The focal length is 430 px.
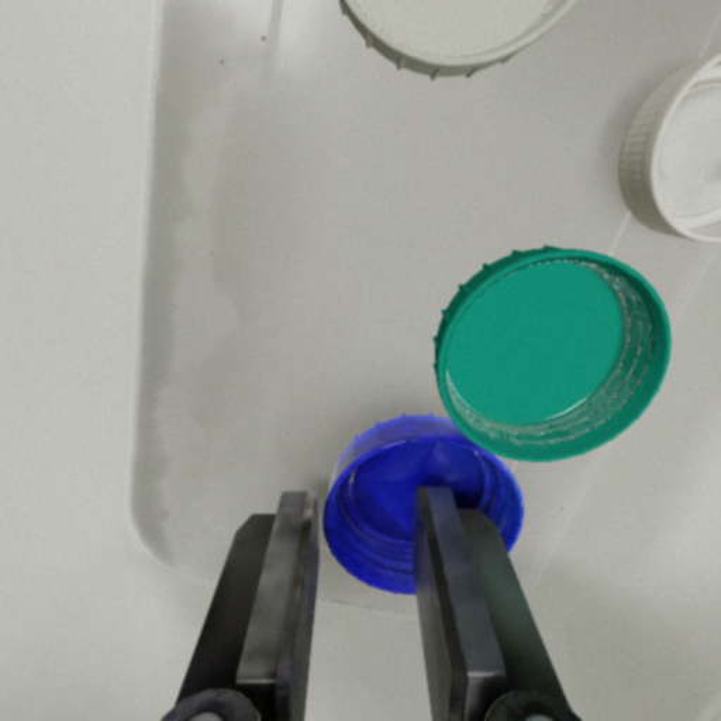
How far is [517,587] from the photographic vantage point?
0.214 ft

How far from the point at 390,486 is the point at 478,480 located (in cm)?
2.0

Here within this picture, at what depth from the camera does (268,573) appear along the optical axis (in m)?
0.06

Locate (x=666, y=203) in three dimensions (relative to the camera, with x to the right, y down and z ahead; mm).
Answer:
(54, -28, 76)

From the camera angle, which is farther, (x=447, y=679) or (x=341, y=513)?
(x=341, y=513)

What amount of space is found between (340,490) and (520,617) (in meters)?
0.05

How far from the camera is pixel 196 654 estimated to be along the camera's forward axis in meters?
0.06

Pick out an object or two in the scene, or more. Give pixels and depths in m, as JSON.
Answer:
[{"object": "green cap", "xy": [571, 317], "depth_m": 0.084}]

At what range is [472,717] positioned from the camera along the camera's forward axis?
53 millimetres

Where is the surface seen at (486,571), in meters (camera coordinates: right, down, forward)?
(0.020, 0.033, 0.068)

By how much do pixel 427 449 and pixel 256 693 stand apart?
0.184 ft

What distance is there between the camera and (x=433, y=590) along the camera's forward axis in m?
0.07

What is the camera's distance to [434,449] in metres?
0.10

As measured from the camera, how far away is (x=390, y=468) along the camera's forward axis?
9.7 cm

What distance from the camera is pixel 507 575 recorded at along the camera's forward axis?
6.7cm

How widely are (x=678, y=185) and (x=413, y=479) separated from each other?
7.6 centimetres

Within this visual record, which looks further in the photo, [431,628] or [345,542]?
[345,542]

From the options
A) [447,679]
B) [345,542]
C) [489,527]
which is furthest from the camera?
[345,542]
